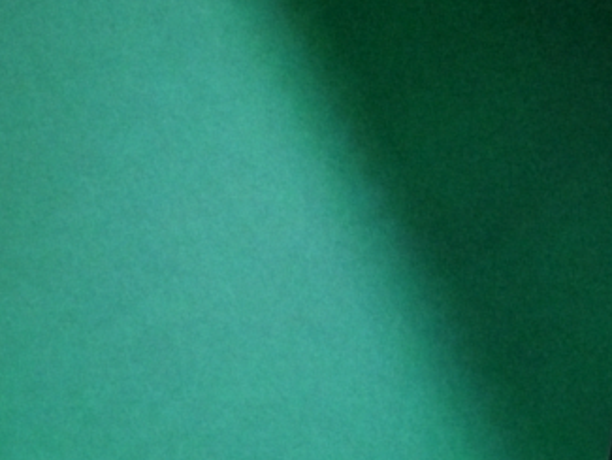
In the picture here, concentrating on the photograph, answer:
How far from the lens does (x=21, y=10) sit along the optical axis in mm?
209

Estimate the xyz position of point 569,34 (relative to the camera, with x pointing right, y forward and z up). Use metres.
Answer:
(0.045, 0.249, 0.033)

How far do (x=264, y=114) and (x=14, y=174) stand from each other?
0.041 metres

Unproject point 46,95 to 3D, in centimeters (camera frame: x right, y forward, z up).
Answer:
(-3.7, 20.5, 1.9)

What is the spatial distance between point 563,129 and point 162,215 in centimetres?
7.3

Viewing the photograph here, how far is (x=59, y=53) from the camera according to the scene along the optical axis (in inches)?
8.21

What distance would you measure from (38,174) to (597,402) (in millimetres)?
91

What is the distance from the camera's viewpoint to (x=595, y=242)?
23.4cm

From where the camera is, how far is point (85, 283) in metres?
0.196

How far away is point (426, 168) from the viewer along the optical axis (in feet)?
0.743

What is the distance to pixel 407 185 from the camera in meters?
0.224

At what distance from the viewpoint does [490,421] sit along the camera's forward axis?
8.40 inches

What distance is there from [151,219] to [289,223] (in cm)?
2.1

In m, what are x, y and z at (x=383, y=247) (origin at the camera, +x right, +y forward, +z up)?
(0.012, 0.218, -0.003)

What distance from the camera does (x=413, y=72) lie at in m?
0.233

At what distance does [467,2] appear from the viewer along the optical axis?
0.243 meters
